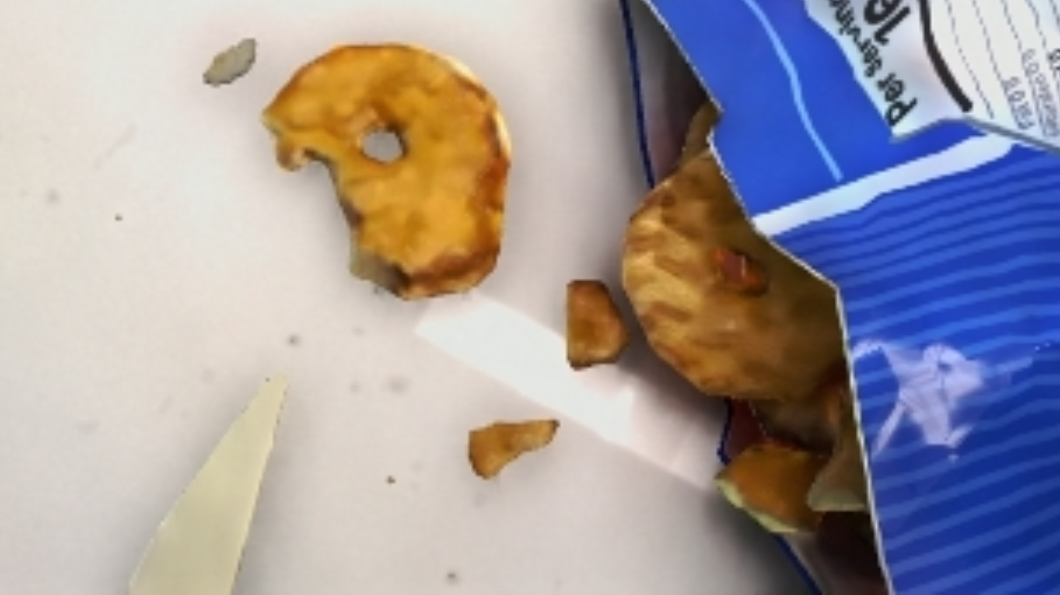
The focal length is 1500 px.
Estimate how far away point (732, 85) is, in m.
0.212
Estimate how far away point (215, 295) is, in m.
0.231
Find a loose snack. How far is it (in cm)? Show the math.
Pixel: (425, 218)
Endpoints: (328, 50), (486, 276)
Apparent size = sqrt((486 - 328)**2 + (276 - 50)**2) = 276 px
Real size ~ 4.4 cm
Depth = focal length * real size / apparent size = 1500 * 4.4 / 276 = 23.9 cm
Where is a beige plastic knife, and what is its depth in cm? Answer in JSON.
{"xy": [232, 481], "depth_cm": 21.9}
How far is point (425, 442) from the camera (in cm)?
22.5
